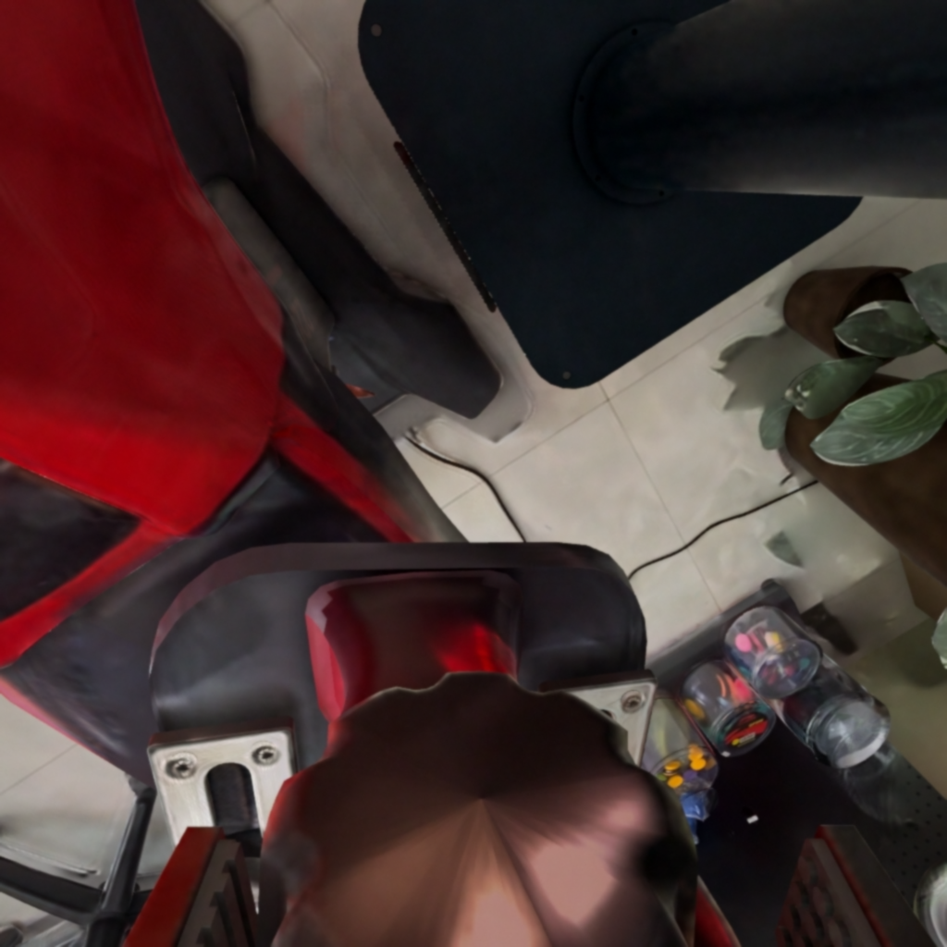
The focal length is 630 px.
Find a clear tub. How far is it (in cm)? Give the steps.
Pixel: (844, 723)
Edge pixels: (806, 683), (871, 754)
Size in pixels = √((871 − 806)² + (754 − 683)²) = 96 px
True size ≈ 19.7 cm
Depth = focal length × true size ÷ size in pixels = 630 × 19.7 ÷ 96 = 129.3 cm
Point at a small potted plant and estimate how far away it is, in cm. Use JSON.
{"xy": [912, 315], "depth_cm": 93.8}
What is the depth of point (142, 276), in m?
0.22
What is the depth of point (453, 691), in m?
0.10
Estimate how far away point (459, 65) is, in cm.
69.9
